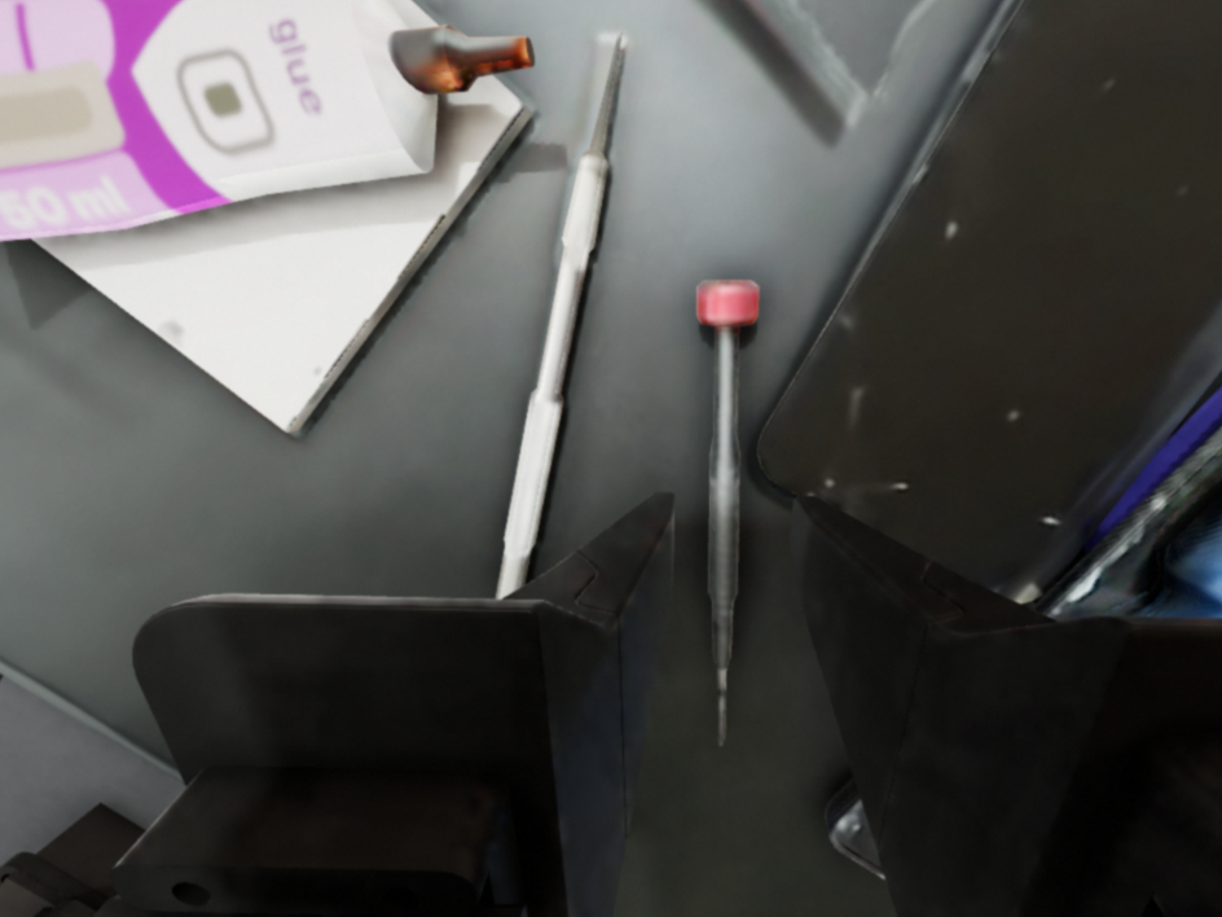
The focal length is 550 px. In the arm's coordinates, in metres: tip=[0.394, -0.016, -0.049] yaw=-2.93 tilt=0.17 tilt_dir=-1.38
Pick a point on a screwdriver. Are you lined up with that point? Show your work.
Screwdriver: at (741, 302)
Spot straight below the gripper: (725, 491)
Error right in the image ≈ 0.002 m
Error up in the image ≈ 0.044 m
Image right, in the arm's axes = (cos(yaw), sin(yaw)) = (cos(-2.93), sin(-2.93)) = (-0.978, -0.210)
Image up, in the arm's axes = (-sin(yaw), cos(yaw)) = (0.210, -0.978)
Move = error right × image right + error up × image up = 0.002 × (-0.978, -0.210) + 0.044 × (0.210, -0.978) = (0.007, -0.043) m
Target = tip + move = (0.394, -0.016) + (0.007, -0.043) = (0.401, -0.059) m
Length of the move = √(0.007² + (-0.043)²) = 0.044 m
Lined up (within 0.02 m)? 0.044 ≥ 0.02, so no
